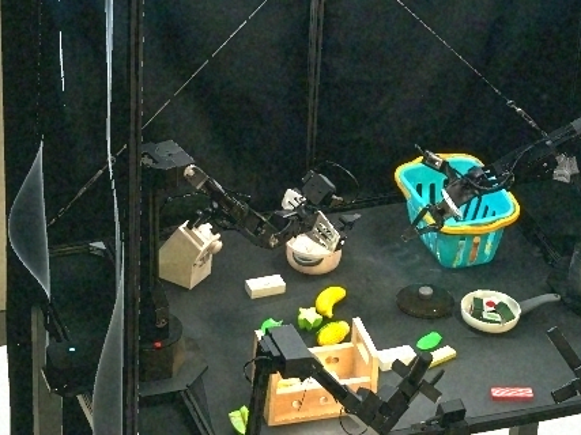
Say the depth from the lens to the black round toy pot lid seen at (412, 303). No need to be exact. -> Its depth is about 4.5 m.
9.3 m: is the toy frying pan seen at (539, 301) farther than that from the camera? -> No.
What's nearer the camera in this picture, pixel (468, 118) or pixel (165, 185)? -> Pixel (165, 185) is closer.
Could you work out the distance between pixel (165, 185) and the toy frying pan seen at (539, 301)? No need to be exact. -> About 0.9 m apart.
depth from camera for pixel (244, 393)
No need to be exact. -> Around 4.3 m.
